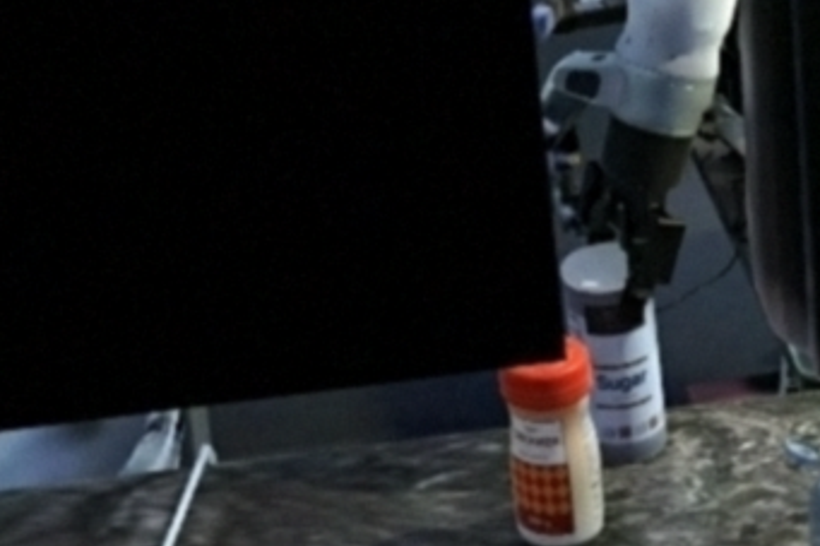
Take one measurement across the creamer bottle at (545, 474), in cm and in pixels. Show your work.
Real size: about 7.3 cm
Opposite edges: (512, 478), (600, 470)
Size in the image = sqrt((600 - 512)^2 + (478 - 470)^2) = 88 px
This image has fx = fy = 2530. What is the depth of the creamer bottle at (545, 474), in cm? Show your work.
Distance = focal length * real size / size in the image = 2530 * 7.3 / 88 = 209.9 cm
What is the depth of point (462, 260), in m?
1.470
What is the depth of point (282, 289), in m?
1.469
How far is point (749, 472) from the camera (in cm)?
216.9
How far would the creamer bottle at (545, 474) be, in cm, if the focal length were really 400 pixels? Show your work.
Distance = focal length * real size / size in the image = 400 * 7.3 / 88 = 33.2 cm
